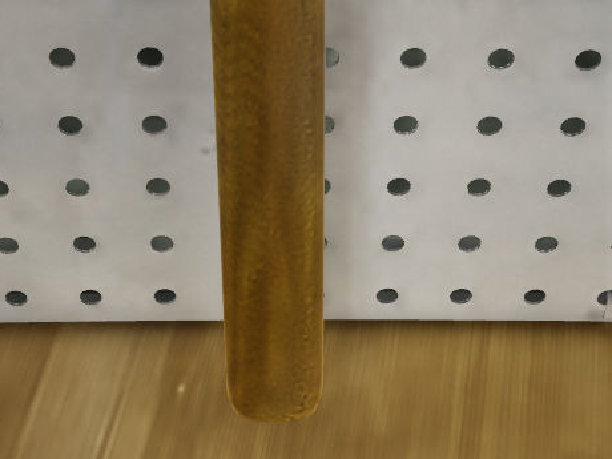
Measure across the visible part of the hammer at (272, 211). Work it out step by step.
Real size ≈ 2.6 cm
Endpoints: (219, 211), (324, 211)
Apparent size = 324 − 219 = 105 px
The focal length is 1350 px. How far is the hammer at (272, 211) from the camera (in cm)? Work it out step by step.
Depth = focal length × real size ÷ apparent size = 1350 × 2.6 ÷ 105 = 33.4 cm
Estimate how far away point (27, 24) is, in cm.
37.9
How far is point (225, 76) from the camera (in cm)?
31.5
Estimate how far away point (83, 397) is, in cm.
45.1
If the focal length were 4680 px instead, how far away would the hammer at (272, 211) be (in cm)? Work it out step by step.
Depth = focal length × real size ÷ apparent size = 4680 × 2.6 ÷ 105 = 115.9 cm
